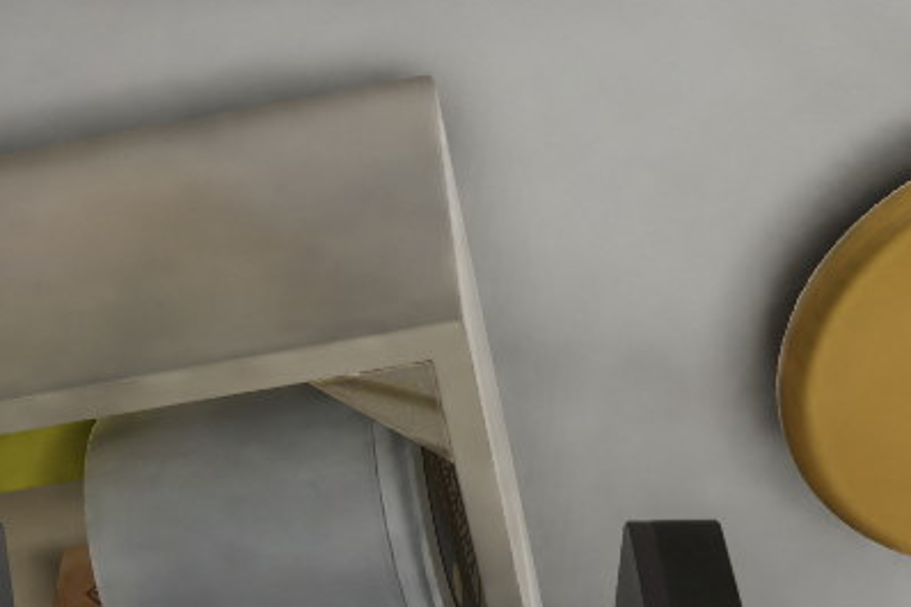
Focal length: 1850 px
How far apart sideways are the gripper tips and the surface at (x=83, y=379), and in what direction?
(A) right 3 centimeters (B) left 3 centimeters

(B) left 3 centimeters

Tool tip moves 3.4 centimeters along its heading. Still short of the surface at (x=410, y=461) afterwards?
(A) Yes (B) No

(A) Yes

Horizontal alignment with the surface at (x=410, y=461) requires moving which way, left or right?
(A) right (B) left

(A) right

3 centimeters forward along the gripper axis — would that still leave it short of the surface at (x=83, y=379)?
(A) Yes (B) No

(A) Yes

